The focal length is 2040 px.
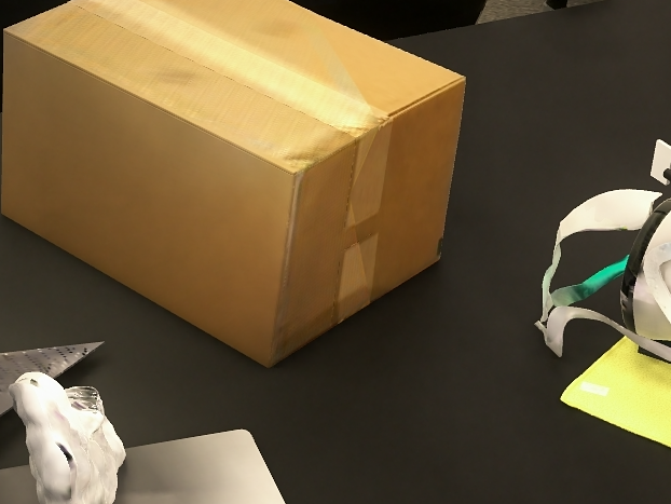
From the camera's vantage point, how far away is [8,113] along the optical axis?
2.46 metres

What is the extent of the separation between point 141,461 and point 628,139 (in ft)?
3.45

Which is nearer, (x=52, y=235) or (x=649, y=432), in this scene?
(x=649, y=432)

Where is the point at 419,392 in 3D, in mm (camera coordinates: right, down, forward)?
(95, 159, 2312)

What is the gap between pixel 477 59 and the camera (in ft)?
10.03

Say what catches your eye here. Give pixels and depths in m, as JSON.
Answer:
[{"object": "brown cardboard box", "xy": [203, 155], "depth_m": 2.267}, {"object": "vr headset", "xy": [659, 289], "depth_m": 2.296}]

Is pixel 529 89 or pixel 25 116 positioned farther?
pixel 529 89

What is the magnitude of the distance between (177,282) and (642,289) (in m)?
0.53

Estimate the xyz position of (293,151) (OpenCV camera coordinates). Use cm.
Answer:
(-4.5, -10.9, 222.6)

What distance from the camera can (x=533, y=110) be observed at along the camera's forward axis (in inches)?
115.60

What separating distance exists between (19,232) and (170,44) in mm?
309

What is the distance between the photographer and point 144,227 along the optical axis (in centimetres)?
237.4

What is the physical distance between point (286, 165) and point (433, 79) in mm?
293

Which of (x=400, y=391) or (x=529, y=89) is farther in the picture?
(x=529, y=89)

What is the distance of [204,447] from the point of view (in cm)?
215.8

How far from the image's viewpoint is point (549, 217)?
8.793 ft

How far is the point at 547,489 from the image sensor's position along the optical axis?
7.169 feet

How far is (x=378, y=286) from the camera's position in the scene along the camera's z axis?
8.049ft
